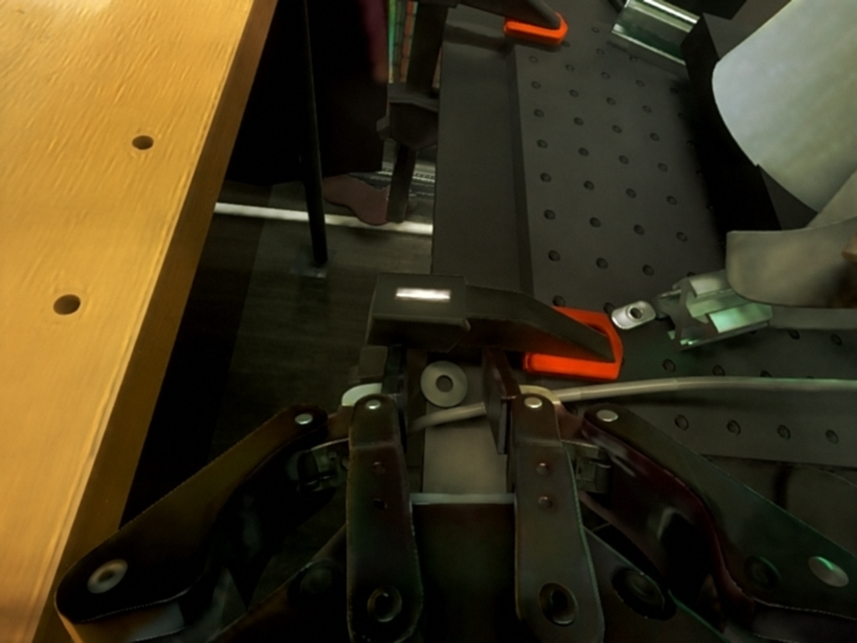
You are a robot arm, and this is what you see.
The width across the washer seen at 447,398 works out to 0.8 inches.
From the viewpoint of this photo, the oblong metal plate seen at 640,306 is 7.4 inches away.
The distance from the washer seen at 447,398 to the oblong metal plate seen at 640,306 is 4.1 inches.
